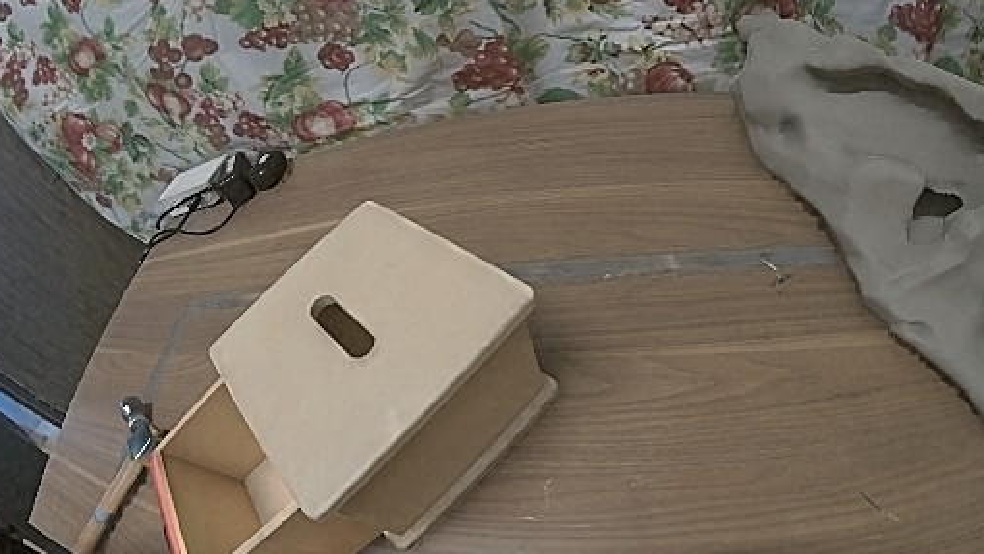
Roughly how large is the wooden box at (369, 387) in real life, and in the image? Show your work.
True size: about 14.9 cm
Opposite edges: (280, 478), (493, 264)
Apparent size = sqrt((493 - 280)^2 + (478 - 264)^2) = 302 px
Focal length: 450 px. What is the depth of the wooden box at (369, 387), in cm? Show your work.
Depth = focal length * true size / apparent size = 450 * 14.9 / 302 = 22.2 cm
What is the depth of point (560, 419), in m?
0.284
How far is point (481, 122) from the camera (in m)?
0.512
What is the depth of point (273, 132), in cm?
59.8
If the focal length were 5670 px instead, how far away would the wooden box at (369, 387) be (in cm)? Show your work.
Depth = focal length * true size / apparent size = 5670 * 14.9 / 302 = 279.7 cm
